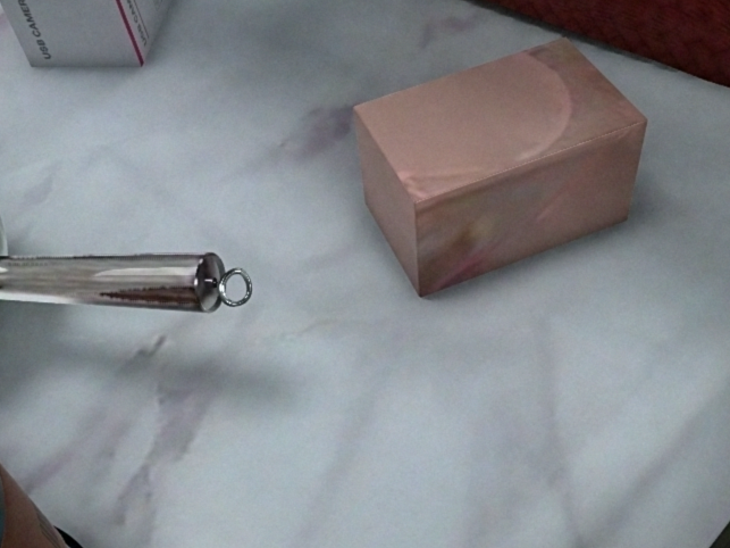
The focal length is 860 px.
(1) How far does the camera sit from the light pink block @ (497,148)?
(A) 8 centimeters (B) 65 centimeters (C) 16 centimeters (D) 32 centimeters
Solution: (D)
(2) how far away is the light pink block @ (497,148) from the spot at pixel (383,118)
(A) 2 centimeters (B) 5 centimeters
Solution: (B)
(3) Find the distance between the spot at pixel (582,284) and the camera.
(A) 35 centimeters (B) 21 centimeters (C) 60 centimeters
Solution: (A)
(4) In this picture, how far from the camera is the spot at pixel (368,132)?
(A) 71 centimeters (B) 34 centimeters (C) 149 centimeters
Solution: (B)
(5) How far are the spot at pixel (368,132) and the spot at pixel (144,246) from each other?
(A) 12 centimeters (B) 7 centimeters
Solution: (A)
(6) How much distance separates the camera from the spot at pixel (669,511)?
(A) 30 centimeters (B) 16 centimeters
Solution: (A)
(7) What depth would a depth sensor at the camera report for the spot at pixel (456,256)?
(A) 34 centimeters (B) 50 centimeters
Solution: (A)
